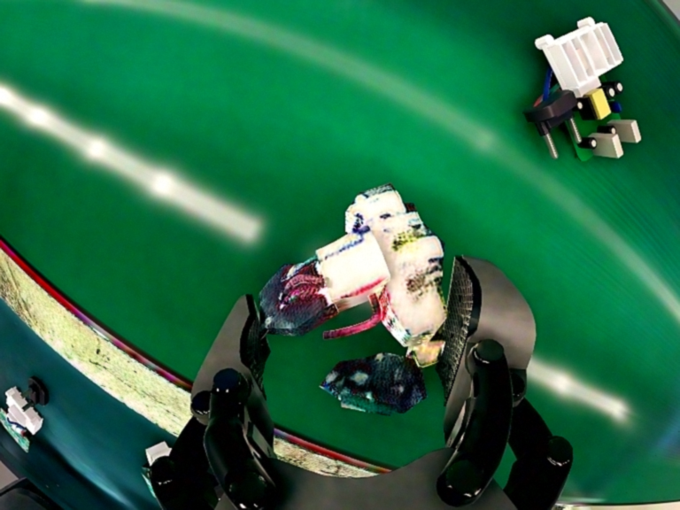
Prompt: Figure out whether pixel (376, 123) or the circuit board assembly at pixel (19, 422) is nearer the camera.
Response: Pixel (376, 123).

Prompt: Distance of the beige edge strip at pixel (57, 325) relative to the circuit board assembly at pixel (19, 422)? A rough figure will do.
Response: 6 inches.

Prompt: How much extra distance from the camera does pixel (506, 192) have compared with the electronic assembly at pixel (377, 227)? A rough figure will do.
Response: 2 inches.

